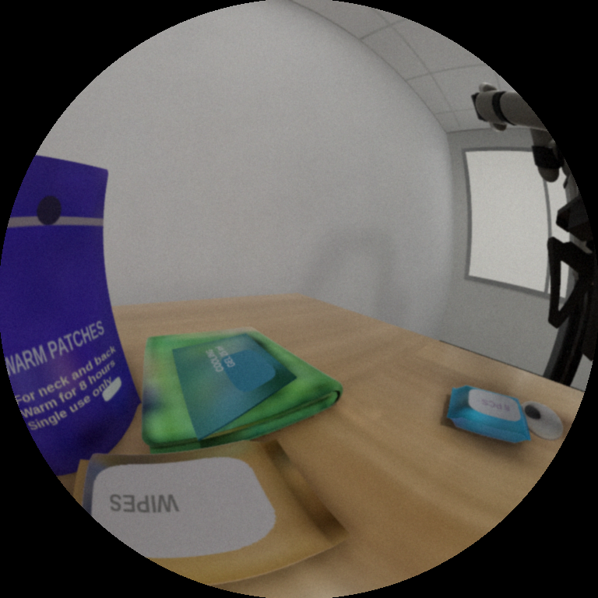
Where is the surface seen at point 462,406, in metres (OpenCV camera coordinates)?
(0.132, 0.087, 0.115)

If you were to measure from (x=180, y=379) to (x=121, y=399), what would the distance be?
5.2cm

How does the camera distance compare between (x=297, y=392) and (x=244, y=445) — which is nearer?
(x=244, y=445)

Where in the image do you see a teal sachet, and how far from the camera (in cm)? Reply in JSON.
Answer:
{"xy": [240, 361], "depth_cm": 16.1}

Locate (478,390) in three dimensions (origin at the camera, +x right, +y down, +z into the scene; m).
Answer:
(0.166, 0.084, 0.127)

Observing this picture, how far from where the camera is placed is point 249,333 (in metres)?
0.234

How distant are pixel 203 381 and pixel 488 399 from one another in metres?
0.235

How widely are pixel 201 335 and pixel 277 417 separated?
136 mm

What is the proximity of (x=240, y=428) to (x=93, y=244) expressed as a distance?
0.158m

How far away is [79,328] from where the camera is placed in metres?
0.075

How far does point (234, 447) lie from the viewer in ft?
0.260

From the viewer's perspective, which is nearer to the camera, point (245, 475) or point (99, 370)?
point (245, 475)

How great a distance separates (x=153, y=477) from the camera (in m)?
0.049

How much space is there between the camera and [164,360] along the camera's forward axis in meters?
0.151

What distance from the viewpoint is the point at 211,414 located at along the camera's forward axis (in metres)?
0.100

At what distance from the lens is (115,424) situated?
82 millimetres

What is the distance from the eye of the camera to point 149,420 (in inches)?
3.32

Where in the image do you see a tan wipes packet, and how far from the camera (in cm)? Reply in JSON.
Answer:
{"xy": [262, 523], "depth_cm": 4.2}

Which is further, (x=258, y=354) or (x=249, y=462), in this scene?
(x=258, y=354)
